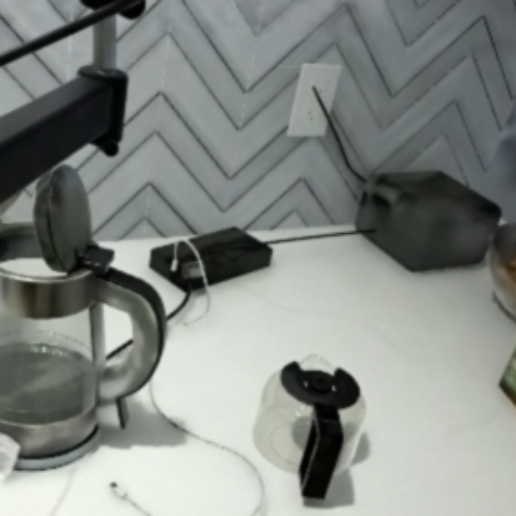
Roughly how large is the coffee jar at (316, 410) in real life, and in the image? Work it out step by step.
True size ≈ 14.1 cm
Opposite edges: (276, 466), (346, 370)
Size in the image = √((346 − 276)² + (466 − 370)²) = 119 px
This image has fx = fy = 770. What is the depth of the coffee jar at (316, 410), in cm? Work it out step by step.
Depth = focal length × true size ÷ size in the image = 770 × 14.1 ÷ 119 = 91.2 cm
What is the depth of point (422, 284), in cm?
135.0
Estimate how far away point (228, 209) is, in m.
1.365
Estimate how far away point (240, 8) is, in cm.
116.0
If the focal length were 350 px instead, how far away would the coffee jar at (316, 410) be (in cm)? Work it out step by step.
Depth = focal length × true size ÷ size in the image = 350 × 14.1 ÷ 119 = 41.5 cm
